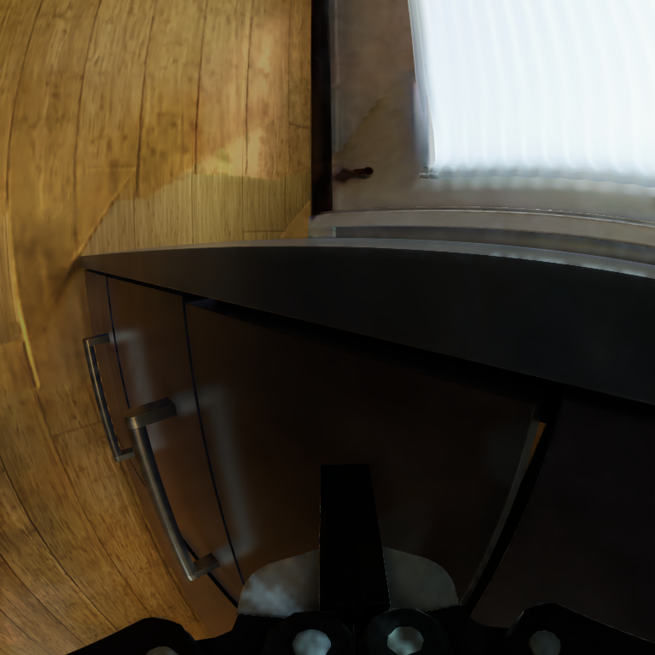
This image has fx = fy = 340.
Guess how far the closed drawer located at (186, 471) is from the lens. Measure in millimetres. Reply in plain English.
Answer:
I'd say 224 mm.
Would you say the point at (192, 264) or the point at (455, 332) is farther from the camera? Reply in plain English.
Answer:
The point at (192, 264), it's more distant.
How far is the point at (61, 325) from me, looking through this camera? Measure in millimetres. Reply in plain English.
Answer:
The point at (61, 325) sits about 522 mm away.
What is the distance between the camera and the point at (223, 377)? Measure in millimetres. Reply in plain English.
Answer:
It's roughly 141 mm from the lens.
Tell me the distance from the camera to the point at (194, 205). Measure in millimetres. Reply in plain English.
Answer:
688 mm.
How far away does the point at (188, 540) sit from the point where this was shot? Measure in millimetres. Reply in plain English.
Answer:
Its depth is about 319 mm.
